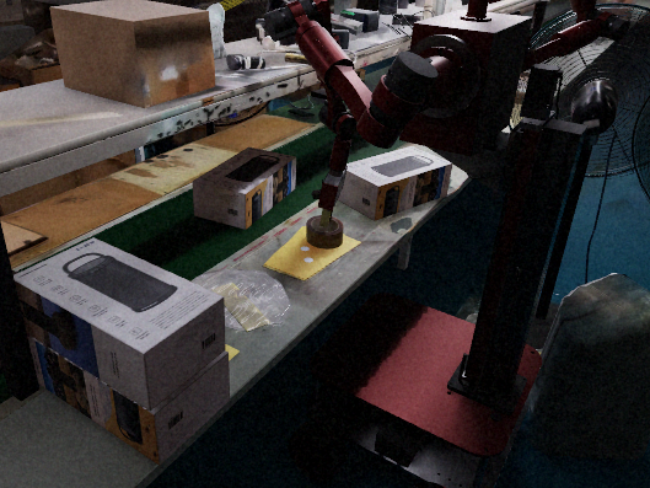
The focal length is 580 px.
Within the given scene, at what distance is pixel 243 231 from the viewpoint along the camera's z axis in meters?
1.757

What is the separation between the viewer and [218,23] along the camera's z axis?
5.332 feet

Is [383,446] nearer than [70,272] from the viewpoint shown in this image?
No

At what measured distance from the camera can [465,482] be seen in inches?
65.40

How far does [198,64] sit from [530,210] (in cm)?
87.5

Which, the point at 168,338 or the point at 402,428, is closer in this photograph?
the point at 168,338

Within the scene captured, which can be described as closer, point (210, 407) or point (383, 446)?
point (210, 407)

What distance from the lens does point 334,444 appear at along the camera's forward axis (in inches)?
68.14

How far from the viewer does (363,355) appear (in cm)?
182.4

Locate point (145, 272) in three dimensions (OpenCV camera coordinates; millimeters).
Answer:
(-339, 53, 1066)

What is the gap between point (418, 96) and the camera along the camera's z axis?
3.457 feet

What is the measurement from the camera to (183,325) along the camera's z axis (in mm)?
939

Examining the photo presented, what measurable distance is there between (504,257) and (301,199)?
756mm

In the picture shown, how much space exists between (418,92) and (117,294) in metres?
0.648

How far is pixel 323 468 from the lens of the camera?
1.742 metres

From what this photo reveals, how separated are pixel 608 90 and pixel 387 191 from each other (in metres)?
0.928

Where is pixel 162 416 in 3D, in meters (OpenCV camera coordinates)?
(-0.270, 0.286, 0.948)

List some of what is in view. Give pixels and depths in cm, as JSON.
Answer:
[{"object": "printed speaker box", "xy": [87, 293], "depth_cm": 99.7}, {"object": "carton", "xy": [145, 52], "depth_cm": 120.4}]
